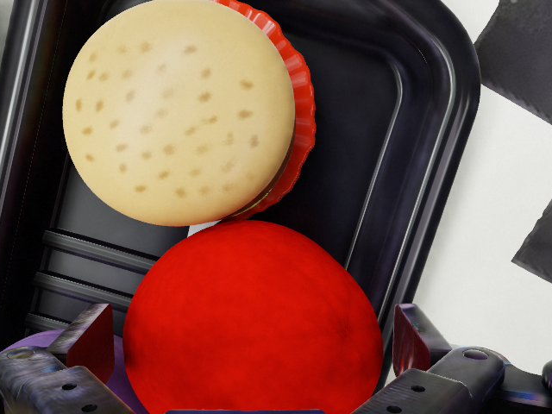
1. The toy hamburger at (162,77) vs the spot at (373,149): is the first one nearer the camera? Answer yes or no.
yes
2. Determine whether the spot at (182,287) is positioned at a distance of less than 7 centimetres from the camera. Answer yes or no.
no
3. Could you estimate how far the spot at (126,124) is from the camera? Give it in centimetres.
around 14.4 centimetres
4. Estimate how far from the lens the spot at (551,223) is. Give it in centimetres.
around 21.5 centimetres
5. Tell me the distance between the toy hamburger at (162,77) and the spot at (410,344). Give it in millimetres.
around 95 millimetres
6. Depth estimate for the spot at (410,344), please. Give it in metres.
around 0.143 metres
